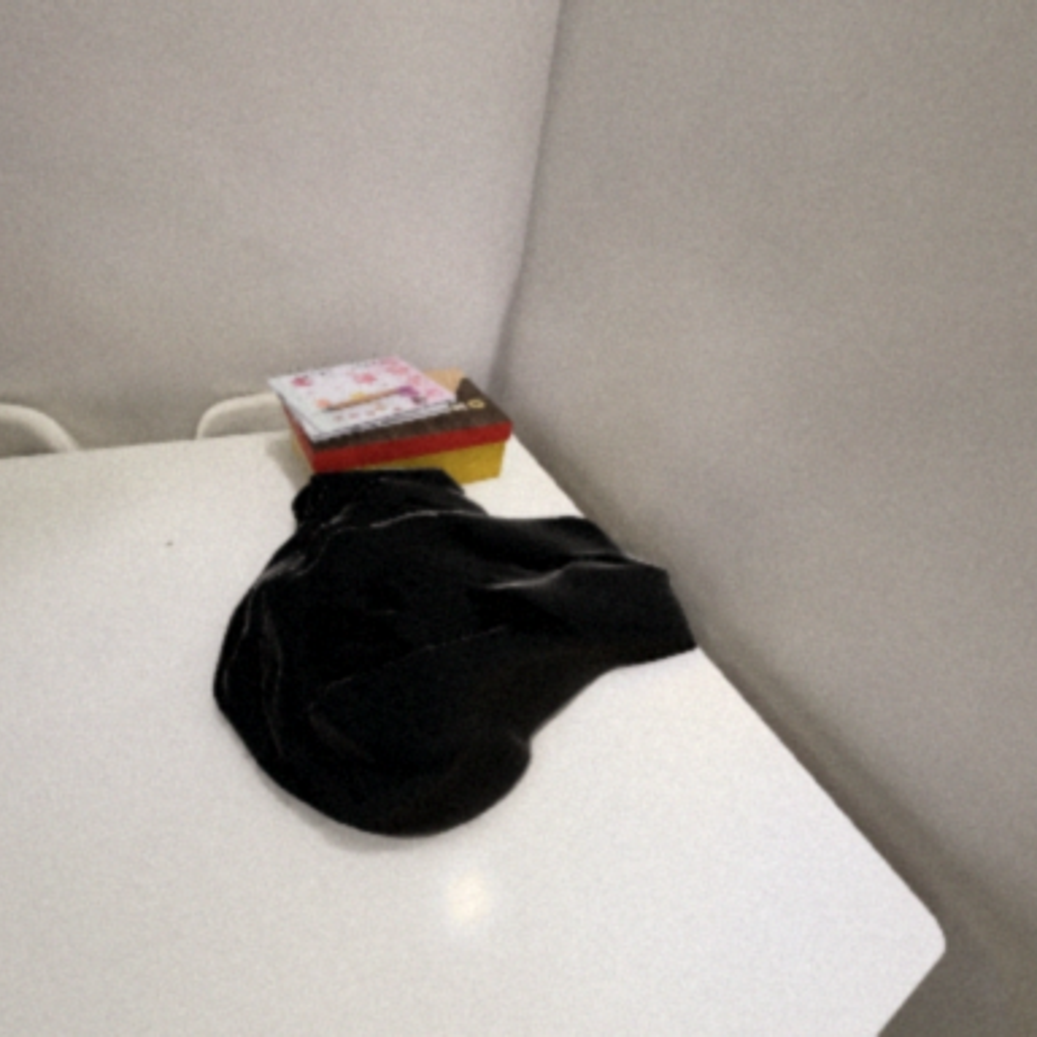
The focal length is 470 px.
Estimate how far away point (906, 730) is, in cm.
42.4
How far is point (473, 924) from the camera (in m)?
0.338
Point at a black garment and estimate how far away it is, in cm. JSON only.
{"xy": [387, 600], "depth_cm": 43.3}
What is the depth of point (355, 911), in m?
0.334
